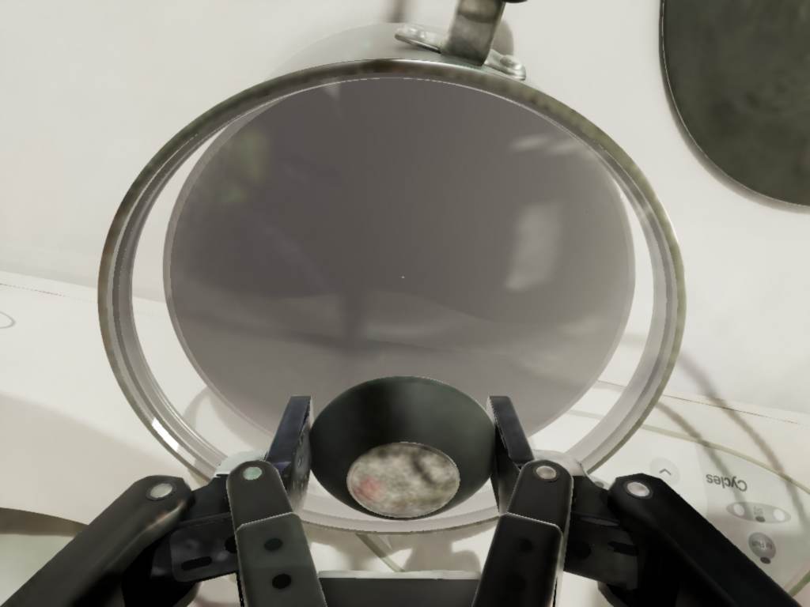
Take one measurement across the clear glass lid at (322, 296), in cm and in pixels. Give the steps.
Real span ≈ 18.2 cm
Edges: (97, 296), (686, 296)
Span in pixels = 686 − 97 = 589 px
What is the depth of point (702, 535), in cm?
11.3
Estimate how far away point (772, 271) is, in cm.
36.4
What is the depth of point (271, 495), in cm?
12.4
